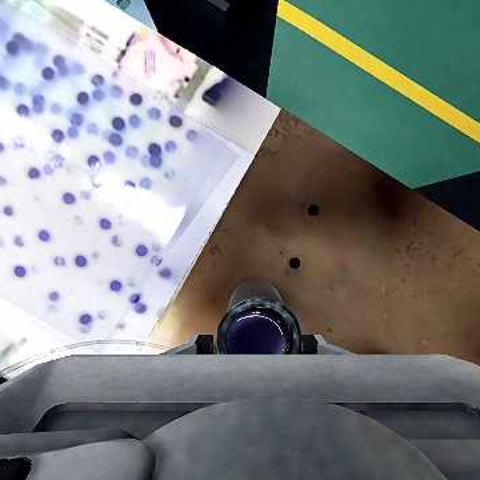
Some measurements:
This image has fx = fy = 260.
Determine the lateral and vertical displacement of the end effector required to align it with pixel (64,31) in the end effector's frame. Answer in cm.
left: 20.6 and up: 29.6
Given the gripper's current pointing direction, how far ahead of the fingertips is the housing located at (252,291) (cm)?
6.0
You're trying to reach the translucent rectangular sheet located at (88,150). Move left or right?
left
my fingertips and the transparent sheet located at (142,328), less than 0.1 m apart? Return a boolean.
false
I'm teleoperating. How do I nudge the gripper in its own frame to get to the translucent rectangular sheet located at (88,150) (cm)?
left: 18.0, up: 16.7 and forward: 11.1
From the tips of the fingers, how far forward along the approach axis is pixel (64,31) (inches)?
4.5
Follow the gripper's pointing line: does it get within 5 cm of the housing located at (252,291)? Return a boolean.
true
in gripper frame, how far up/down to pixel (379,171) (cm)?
up: 14.6
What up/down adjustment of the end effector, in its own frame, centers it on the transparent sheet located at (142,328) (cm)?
down: 3.3
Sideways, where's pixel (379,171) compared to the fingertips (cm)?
right: 14.2
